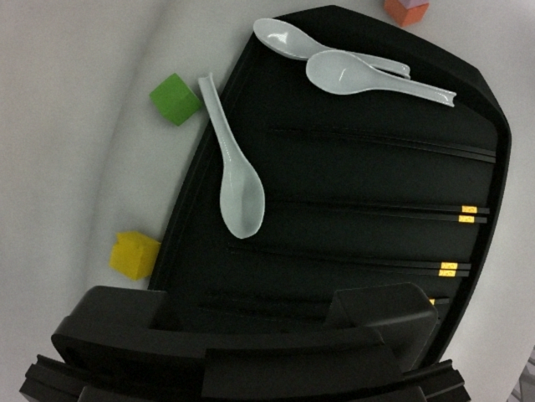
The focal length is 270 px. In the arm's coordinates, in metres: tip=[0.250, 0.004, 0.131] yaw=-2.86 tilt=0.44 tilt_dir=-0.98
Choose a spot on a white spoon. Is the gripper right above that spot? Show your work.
White spoon: at (235, 199)
Where the gripper would land: (272, 295)
Error right in the image: about -0.030 m
Error up in the image: about 0.086 m
Image right, in the arm's axes = (cos(yaw), sin(yaw)) = (cos(-2.86), sin(-2.86)) = (-0.961, -0.278)
Image up, in the arm's axes = (-sin(yaw), cos(yaw)) = (0.278, -0.961)
Move = error right * image right + error up * image up = -0.030 * (-0.961, -0.278) + 0.086 * (0.278, -0.961) = (0.053, -0.074) m
Goal = tip + move = (0.250, 0.004) + (0.053, -0.074) = (0.303, -0.070) m
Distance to move = sqrt(0.053^2 + (-0.074)^2) = 0.091 m
Lined up (within 0.02 m)? 0.091 >= 0.02, so no
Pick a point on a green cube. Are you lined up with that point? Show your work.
Green cube: at (176, 92)
Where the gripper would land: (272, 295)
Error right in the image: about -0.081 m
Error up in the image: about 0.184 m
Image right, in the arm's axes = (cos(yaw), sin(yaw)) = (cos(-2.86), sin(-2.86)) = (-0.961, -0.278)
Image up, in the arm's axes = (-sin(yaw), cos(yaw)) = (0.278, -0.961)
Move = error right * image right + error up * image up = -0.081 * (-0.961, -0.278) + 0.184 * (0.278, -0.961) = (0.129, -0.154) m
Goal = tip + move = (0.250, 0.004) + (0.129, -0.154) = (0.379, -0.150) m
Distance to move = sqrt(0.129^2 + (-0.154)^2) = 0.201 m
Lined up (within 0.02 m)? 0.201 >= 0.02, so no
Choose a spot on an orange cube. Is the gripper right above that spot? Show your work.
Orange cube: at (416, 15)
Where the gripper would land: (272, 295)
Error right in the image: about 0.169 m
Error up in the image: about 0.286 m
Image right, in the arm's axes = (cos(yaw), sin(yaw)) = (cos(-2.86), sin(-2.86)) = (-0.961, -0.278)
Image up, in the arm's axes = (-sin(yaw), cos(yaw)) = (0.278, -0.961)
Move = error right * image right + error up * image up = 0.169 * (-0.961, -0.278) + 0.286 * (0.278, -0.961) = (-0.083, -0.322) m
Goal = tip + move = (0.250, 0.004) + (-0.083, -0.322) = (0.167, -0.318) m
Distance to move = sqrt((-0.083)^2 + (-0.322)^2) = 0.333 m
Lined up (within 0.02 m)? 0.333 >= 0.02, so no
